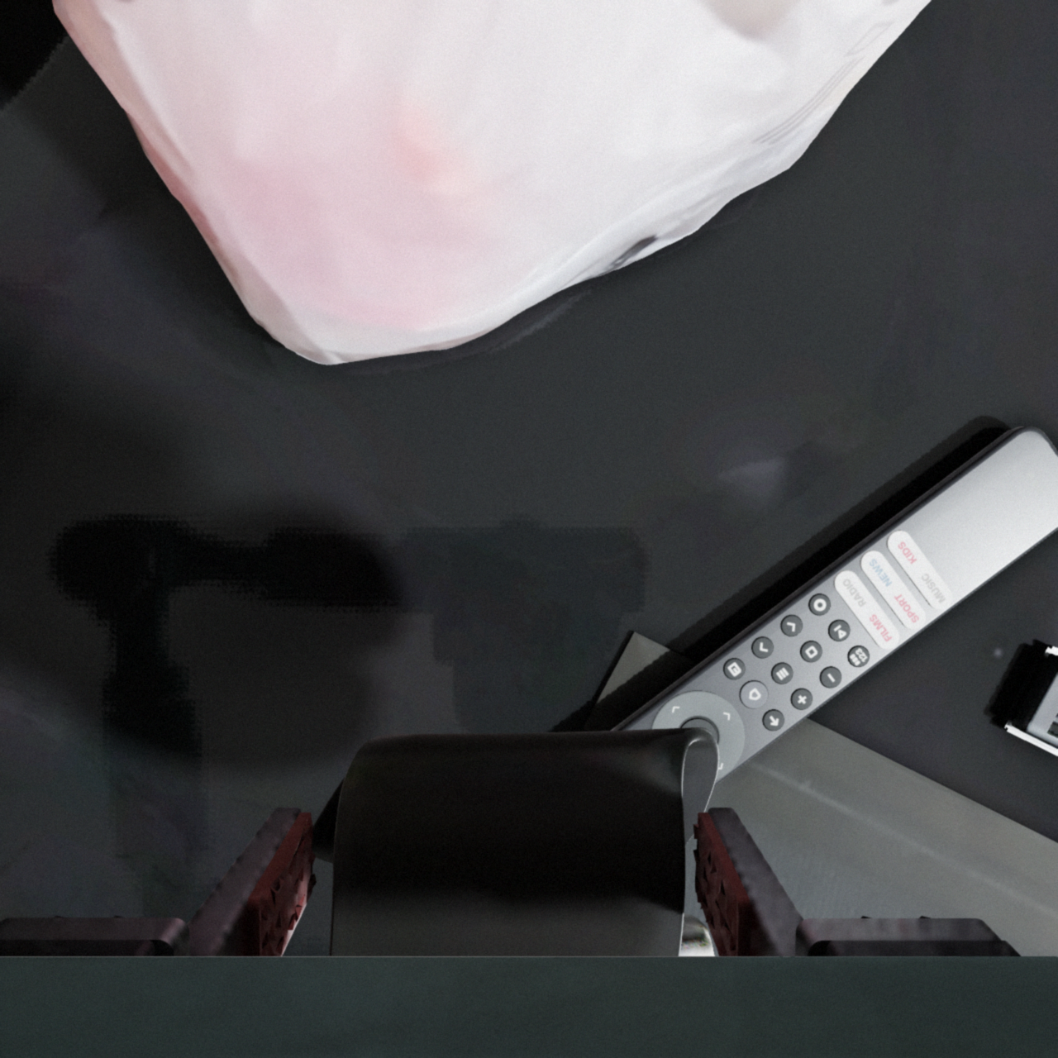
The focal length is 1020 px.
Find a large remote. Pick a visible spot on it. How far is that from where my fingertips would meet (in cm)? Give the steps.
Where the fingertips would meet: pixel (504, 851), depth ≈ 20.5 cm
Large remote: pixel (883, 599), depth ≈ 34.6 cm
Forward = object depth − fingertip depth = 34.6 − 20.5 = 14.1 cm
Right of the fingertips ≈ 12.5 cm
Down from the fingertips ≈ -4.1 cm
Total distance = √(forward² + right² + down²) = √(14.1² + 12.5² + (-4.1)²) = 19.3 cm
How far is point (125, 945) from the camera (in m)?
0.130
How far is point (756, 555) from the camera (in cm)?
36.1
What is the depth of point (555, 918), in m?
0.191
